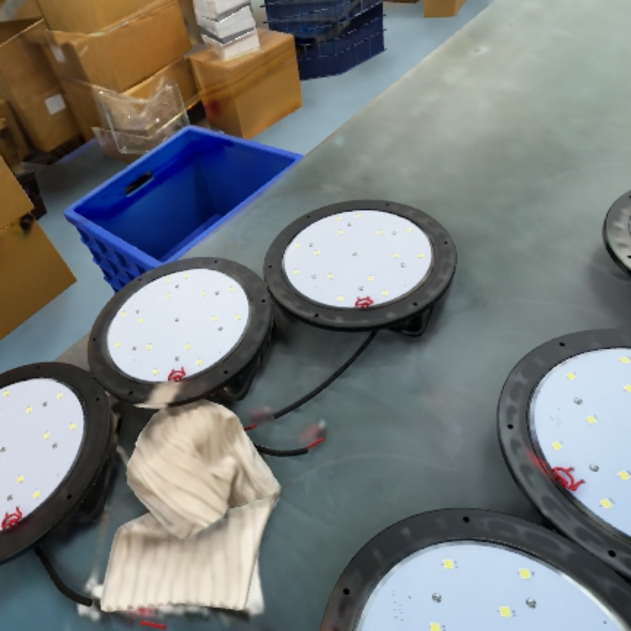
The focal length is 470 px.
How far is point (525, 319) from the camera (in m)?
0.466
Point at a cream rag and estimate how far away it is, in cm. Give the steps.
Location: (196, 472)
Edges: (143, 502), (264, 527)
Apparent size = √((264 - 143)² + (527 - 502)²) = 124 px
Physical size ≈ 10.3 cm
Distance = focal length × physical size / apparent size = 470 × 10.3 / 124 = 39.0 cm
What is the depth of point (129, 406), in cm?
49.6
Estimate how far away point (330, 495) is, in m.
0.391
